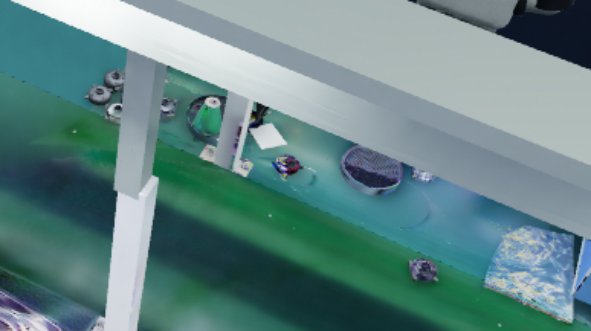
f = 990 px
- Determine the physical width of the crumpled plastic bag at [523, 272].
[A] 0.10m
[B] 0.16m
- [B] 0.16m
- How far off is the white upright post at [232, 150] from whoever took this picture?
[A] 2.00m
[B] 3.99m
- [A] 2.00m
